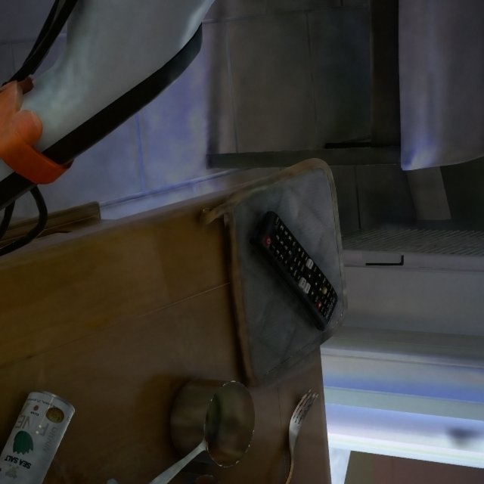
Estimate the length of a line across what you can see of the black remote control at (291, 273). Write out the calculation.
Physical size ≈ 4.3 cm
Edge pixels: (281, 282), (311, 258)
Size in pixels = sqrt((311 - 281)^2 + (282 - 258)^2) = 38 px
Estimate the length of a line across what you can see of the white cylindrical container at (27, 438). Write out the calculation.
Physical size ≈ 4.0 cm
Edge pixels: (11, 431), (55, 451)
Size in pixels = sqrt((55 - 11)^2 + (451 - 431)^2) = 48 px
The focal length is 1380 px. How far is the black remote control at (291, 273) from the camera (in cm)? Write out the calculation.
Depth = focal length * physical size / size in pixels = 1380 * 4.3 / 38 = 156.2 cm
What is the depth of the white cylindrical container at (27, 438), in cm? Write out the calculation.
Depth = focal length * physical size / size in pixels = 1380 * 4.0 / 48 = 115.0 cm
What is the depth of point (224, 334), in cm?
140.6
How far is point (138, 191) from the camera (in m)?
2.65
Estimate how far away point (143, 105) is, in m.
0.69
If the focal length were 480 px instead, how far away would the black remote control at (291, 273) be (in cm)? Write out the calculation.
Depth = focal length * physical size / size in pixels = 480 * 4.3 / 38 = 54.3 cm
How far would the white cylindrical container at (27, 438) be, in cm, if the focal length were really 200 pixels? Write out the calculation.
Depth = focal length * physical size / size in pixels = 200 * 4.0 / 48 = 16.7 cm
